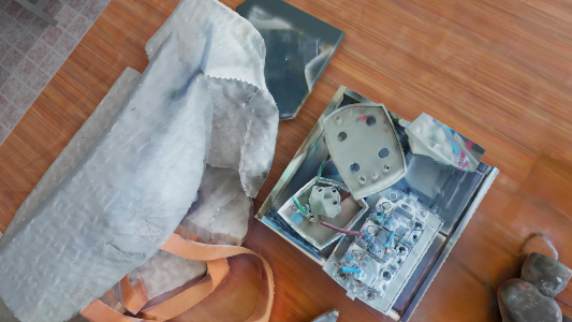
Q1. I want to know how far the ball peen hammer seen at <521, 299> is from the tote bag seen at <177, 145>. (in cm)
A1. 35 cm

Q2. I want to know how far the light grey electrical component seen at <406, 242> is from the surface at <184, 152>. (in cm)
A2. 22 cm

Q3. I want to know how far the open electrical box seen at <311, 204> is from the surface at <436, 99>. (in cm)
A3. 20 cm

Q4. I want to know how far the surface at <252, 70> is from the surface at <44, 278>. (in cm)
A4. 33 cm

Q5. I want to know how far the surface at <355, 208> is from the surface at <306, 8>. (in cm)
A5. 27 cm

Q6. How far away does the open electrical box seen at <311, 204> sit from the point where this was shot? (in cm)
A6. 31 cm

Q7. How far back from the lens is the light grey electrical component seen at <406, 242>? (in cm)
A7. 29 cm

Q8. Please report the distance between the lens and the tote bag seen at <177, 145>. (in cm)
A8. 33 cm

